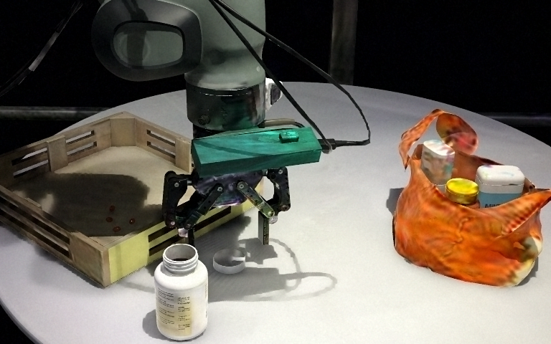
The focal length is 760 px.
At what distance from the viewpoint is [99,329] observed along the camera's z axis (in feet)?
2.705

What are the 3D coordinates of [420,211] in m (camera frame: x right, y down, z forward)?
(0.178, 0.049, 0.929)

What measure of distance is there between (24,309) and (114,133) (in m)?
0.415

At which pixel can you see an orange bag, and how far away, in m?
[442,248], 0.925 m

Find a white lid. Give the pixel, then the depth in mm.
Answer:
(230, 264), 924 mm

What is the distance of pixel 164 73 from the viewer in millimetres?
775

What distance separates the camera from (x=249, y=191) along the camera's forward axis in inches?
34.58

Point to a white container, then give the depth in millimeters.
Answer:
[183,265], 777 millimeters

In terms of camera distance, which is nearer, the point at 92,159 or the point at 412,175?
the point at 412,175

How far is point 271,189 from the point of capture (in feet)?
3.658

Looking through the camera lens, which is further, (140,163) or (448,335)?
(140,163)

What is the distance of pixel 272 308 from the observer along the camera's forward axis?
86.8cm

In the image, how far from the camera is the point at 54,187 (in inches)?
42.96

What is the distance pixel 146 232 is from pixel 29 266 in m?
0.151

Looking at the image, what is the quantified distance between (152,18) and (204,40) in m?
0.058

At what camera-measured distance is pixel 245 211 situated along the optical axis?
1053 mm

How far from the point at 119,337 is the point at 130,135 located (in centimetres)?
46.4

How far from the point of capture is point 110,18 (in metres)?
0.750

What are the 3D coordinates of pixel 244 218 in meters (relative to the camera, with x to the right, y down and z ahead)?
(-0.043, 0.064, 1.039)
